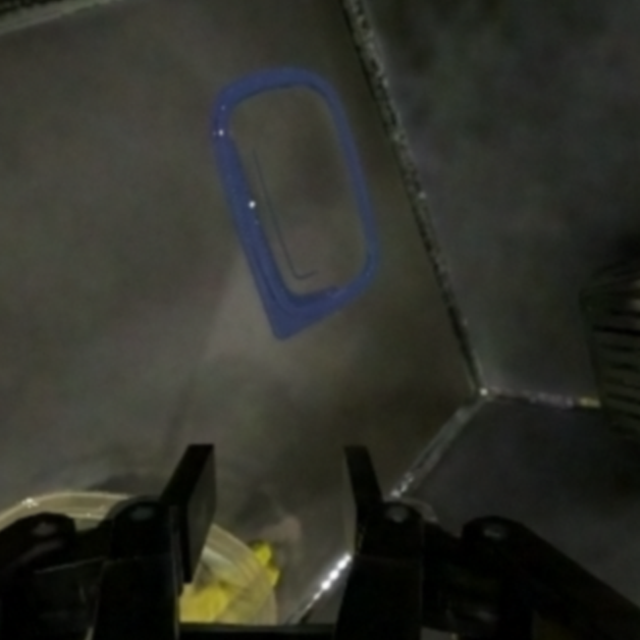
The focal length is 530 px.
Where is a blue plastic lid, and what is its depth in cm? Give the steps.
Position in the image: (272, 284)
Endpoints: (257, 73), (336, 310)
Size in pixels = √((336 − 257)² + (310 − 73)²) = 250 px
Actual size ≈ 15.8 cm
Distance from the camera = focal length × actual size / size in pixels = 530 × 15.8 / 250 = 33.5 cm
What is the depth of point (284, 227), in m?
0.36
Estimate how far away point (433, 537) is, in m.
0.11
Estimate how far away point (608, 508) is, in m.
0.36
